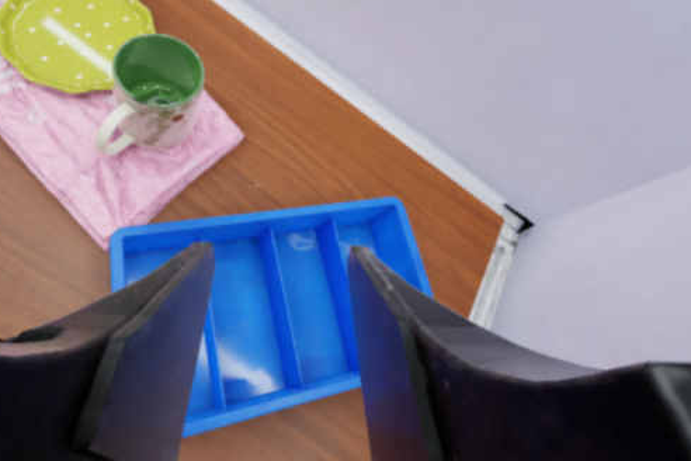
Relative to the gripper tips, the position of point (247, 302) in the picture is lower.
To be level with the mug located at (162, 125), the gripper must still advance 12.6 inches.
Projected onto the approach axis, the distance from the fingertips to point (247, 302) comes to 7.0 inches.
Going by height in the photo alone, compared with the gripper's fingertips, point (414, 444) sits lower.
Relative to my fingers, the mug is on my left.
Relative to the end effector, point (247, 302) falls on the left.
